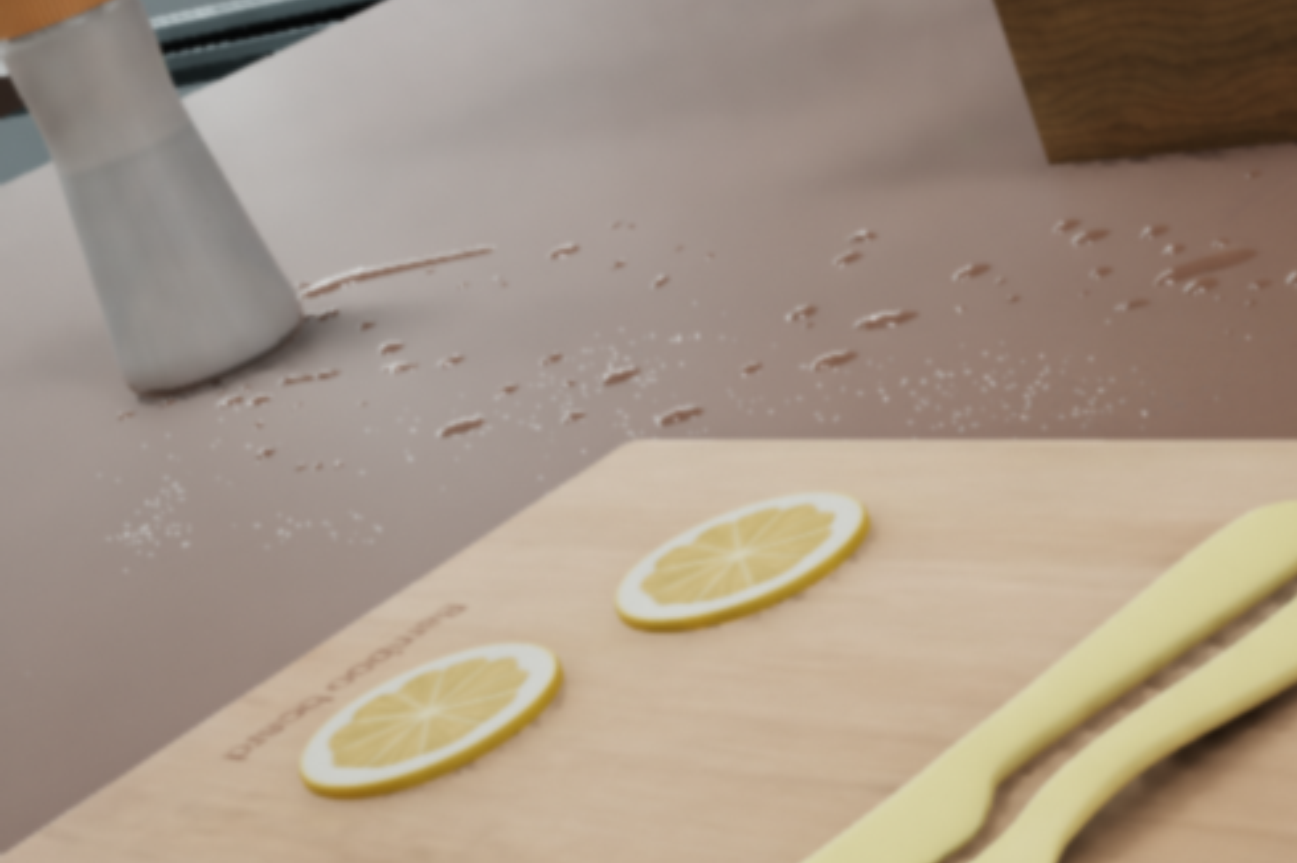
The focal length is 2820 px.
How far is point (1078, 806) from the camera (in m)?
0.441
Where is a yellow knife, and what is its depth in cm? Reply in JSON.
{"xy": [919, 843], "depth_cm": 45.9}
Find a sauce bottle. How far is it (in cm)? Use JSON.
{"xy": [112, 136], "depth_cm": 100.0}
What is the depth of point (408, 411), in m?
0.897
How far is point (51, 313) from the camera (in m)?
1.264
